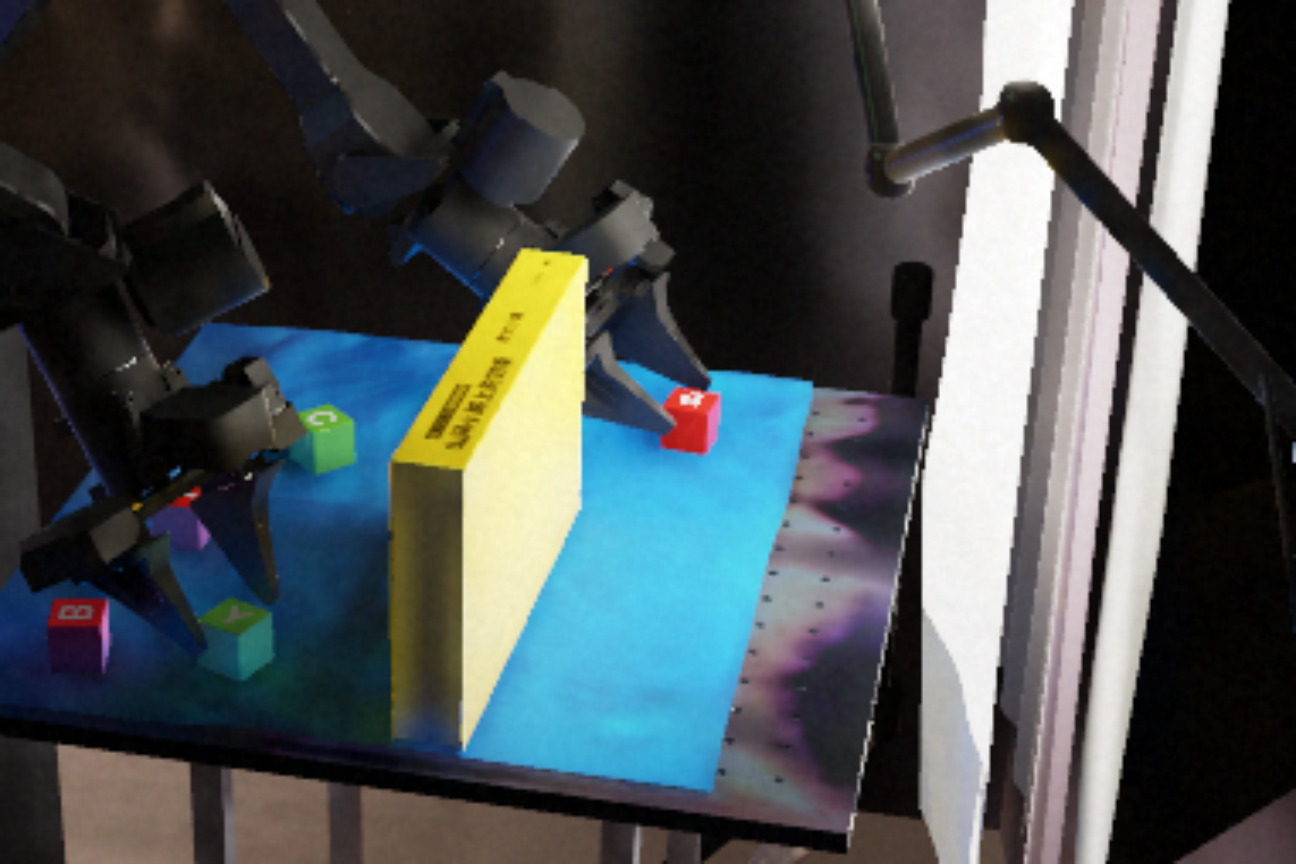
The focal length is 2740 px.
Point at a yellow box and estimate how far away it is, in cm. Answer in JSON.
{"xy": [460, 501], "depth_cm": 135.9}
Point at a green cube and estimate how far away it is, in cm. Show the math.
Location: (239, 624)
Opposite edges: (234, 598), (234, 679)
Span in the image = 679 - 598 = 81 px
Real span ≈ 4.5 cm
Depth = focal length * real span / span in the image = 2740 * 4.5 / 81 = 152.2 cm
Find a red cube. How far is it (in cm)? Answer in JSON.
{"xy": [682, 437], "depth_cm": 171.8}
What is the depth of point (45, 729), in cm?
145.9
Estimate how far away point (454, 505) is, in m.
1.361
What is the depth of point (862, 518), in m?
1.653
